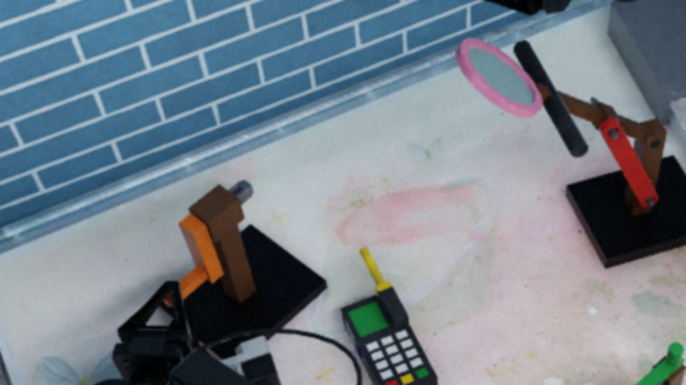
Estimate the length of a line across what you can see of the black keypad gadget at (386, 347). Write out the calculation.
Physical span ≈ 6.3 cm
Opposite edges: (361, 360), (415, 334)
Apparent span = sqrt((415 - 361)^2 + (360 - 334)^2) = 60 px
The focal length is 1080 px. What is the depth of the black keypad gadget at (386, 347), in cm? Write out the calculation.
Depth = focal length * physical span / apparent span = 1080 * 6.3 / 60 = 113.4 cm
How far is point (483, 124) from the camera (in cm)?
129.4
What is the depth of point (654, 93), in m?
1.26
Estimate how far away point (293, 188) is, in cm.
125.4
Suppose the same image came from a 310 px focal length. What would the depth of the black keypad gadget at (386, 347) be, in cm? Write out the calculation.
Depth = focal length * physical span / apparent span = 310 * 6.3 / 60 = 32.5 cm
